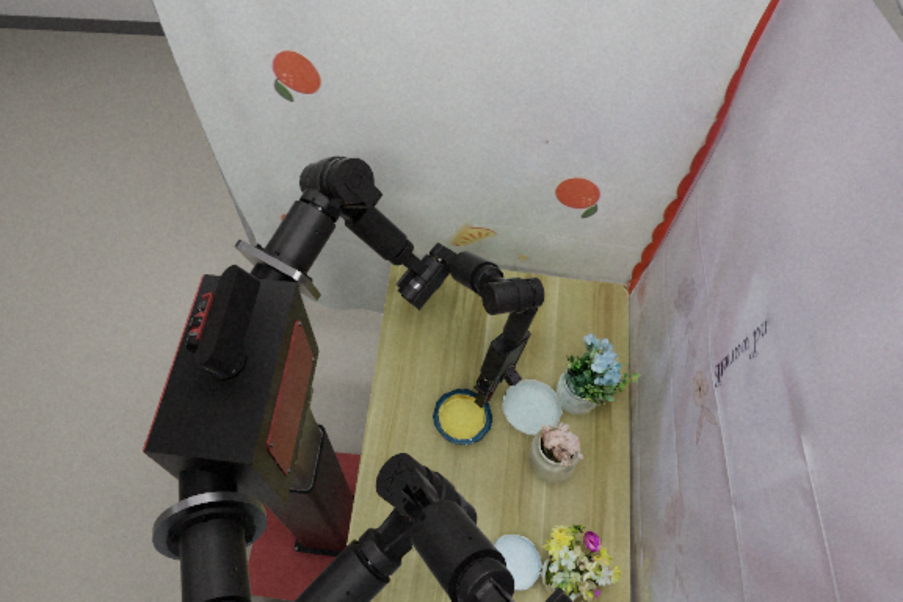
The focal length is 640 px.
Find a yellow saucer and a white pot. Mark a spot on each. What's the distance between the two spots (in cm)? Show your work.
Yellow saucer: pixel (452, 417), depth ≈ 150.5 cm
White pot: pixel (585, 392), depth ≈ 138.5 cm
Offset in the image plane ≈ 29.0 cm
Depth offset = 150.5 − 138.5 = 12.0 cm
Distance = √(offset in the image plane² + depth offset²) = √(29.0² + 12.0²) = 31.4 cm
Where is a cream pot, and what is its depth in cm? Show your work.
Pixel: (546, 455)
Edge pixels: (534, 437), (573, 467)
Apparent size = √((573 − 534)² + (467 − 437)²) = 49 px
Real size ≈ 10.5 cm
Distance = focal length × real size / apparent size = 640 × 10.5 / 49 = 137.1 cm
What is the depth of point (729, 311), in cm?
102.2
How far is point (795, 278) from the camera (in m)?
0.841
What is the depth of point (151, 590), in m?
2.021
